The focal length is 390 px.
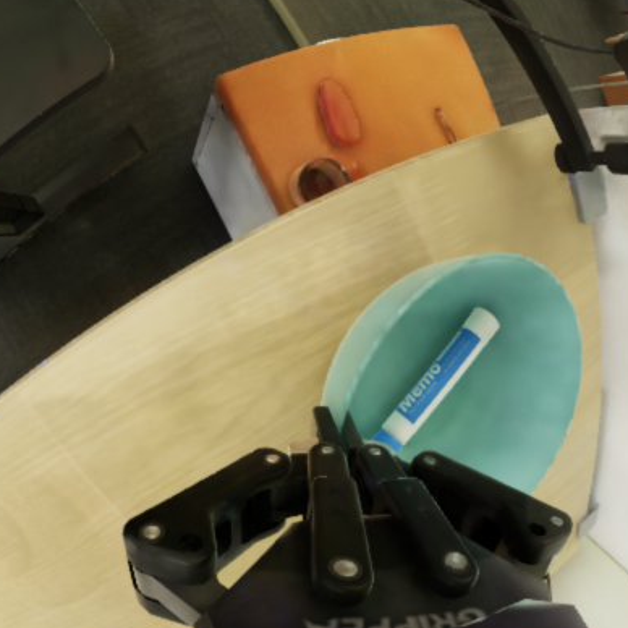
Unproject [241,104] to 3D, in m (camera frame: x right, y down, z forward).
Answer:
(-0.075, -0.252, 0.417)

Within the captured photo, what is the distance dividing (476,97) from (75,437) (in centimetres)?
66.6

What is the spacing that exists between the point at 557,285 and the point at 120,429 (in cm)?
27.2

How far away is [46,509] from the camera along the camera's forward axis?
0.213 metres

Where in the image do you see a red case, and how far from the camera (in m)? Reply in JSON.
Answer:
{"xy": [340, 106], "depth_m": 0.443}

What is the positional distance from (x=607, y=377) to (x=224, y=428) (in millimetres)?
503

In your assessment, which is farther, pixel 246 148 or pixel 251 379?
pixel 246 148

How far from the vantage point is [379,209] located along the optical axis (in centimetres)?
25.9

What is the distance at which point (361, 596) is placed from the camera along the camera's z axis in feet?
0.198

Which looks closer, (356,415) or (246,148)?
(356,415)

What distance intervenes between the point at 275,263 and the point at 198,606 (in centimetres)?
20.2

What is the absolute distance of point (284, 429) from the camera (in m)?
0.267

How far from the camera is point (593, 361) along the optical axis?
15.43 inches

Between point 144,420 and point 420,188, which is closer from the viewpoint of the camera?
point 144,420

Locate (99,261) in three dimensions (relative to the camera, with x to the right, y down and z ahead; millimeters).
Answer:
(-508, -147, 848)

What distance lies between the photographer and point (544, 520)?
0.290 ft

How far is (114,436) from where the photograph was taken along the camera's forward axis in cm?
22.5

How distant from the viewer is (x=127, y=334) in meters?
0.218
